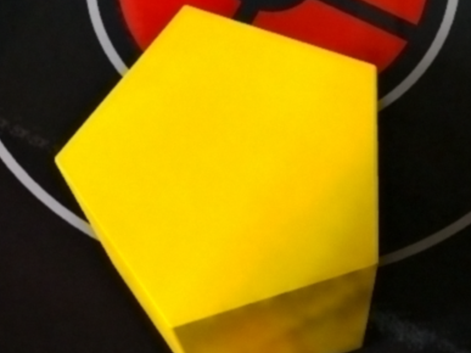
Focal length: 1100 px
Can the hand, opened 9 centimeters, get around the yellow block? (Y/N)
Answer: Y
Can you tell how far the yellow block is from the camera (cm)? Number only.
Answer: 12.5
